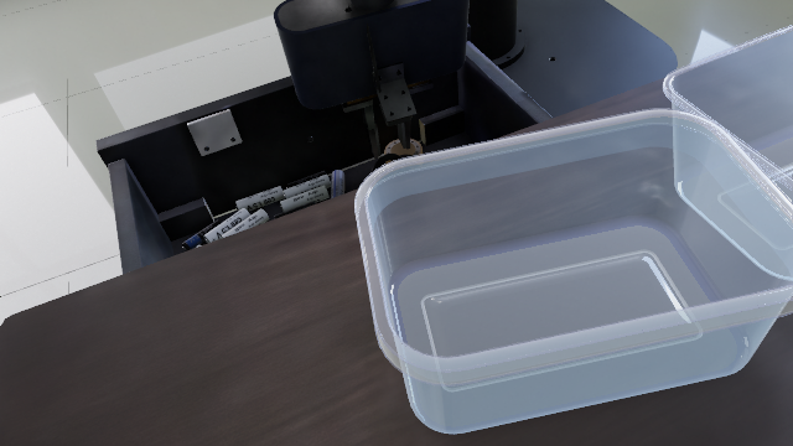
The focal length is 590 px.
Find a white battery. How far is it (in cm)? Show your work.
Pixel: (317, 197)
Endpoints: (281, 206), (327, 191)
Size in pixels = sqrt((327 - 281)^2 + (206 - 191)^2) = 48 px
True size ≈ 4.9 cm
Depth = focal length * true size / size in pixels = 590 * 4.9 / 48 = 60.2 cm
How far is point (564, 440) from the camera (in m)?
0.261
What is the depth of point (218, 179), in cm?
59.3
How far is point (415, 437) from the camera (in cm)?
26.9
